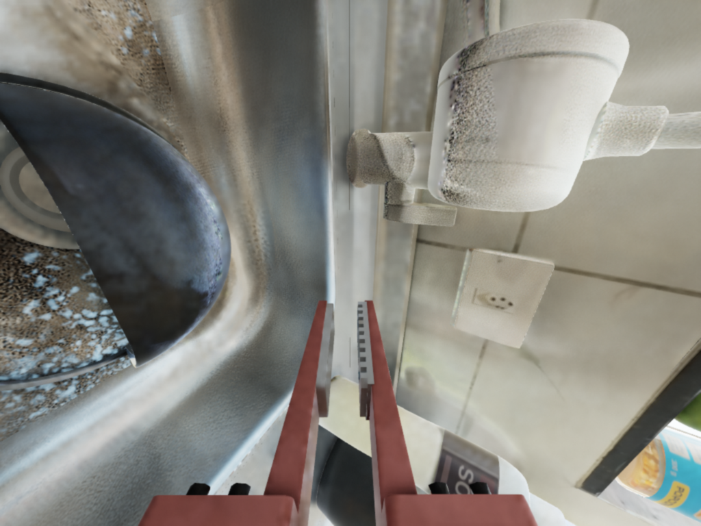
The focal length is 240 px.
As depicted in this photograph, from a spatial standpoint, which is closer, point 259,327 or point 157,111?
point 157,111

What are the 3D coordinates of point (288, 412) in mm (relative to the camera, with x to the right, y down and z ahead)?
(-17, 41, 66)

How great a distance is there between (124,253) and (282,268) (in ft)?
0.55

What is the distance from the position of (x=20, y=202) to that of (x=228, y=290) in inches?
6.35

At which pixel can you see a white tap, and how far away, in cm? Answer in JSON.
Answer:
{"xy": [507, 104], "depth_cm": 13.1}

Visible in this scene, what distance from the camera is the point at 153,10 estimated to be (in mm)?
174

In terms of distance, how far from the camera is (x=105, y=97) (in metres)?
0.17

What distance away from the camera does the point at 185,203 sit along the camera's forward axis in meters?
0.14

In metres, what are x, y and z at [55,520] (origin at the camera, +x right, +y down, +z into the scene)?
(-0.190, 0.166, 0.155)

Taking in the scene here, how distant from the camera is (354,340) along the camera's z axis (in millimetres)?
350

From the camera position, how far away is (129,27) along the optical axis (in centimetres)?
16.6

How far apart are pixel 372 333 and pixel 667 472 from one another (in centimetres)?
43.7

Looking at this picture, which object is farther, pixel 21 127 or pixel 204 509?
pixel 21 127

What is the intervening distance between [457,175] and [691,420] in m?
0.37

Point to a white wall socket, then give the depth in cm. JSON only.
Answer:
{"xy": [502, 310], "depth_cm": 28.8}

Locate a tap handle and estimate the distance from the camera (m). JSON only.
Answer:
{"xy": [391, 211], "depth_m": 0.231}

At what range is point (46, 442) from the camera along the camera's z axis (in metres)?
0.17

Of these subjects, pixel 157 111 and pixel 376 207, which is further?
pixel 376 207

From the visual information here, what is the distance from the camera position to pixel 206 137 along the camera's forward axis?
0.722 feet

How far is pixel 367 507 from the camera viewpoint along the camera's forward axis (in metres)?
0.32
